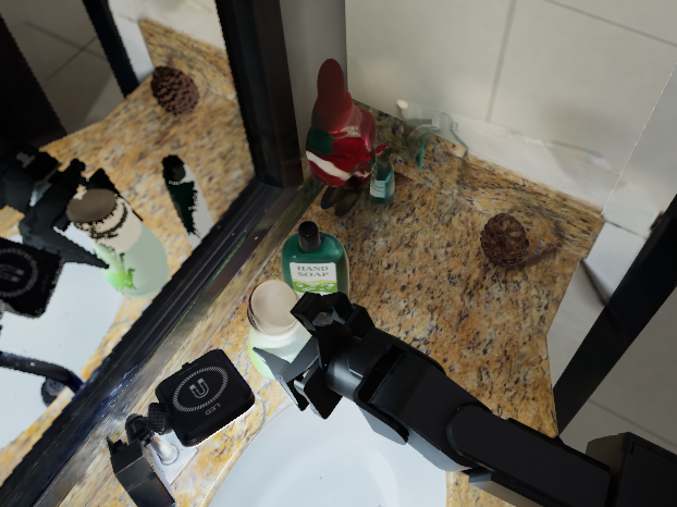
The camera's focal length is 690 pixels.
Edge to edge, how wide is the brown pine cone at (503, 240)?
6 cm
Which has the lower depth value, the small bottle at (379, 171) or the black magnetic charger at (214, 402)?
The black magnetic charger
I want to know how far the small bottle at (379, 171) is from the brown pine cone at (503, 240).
19 cm
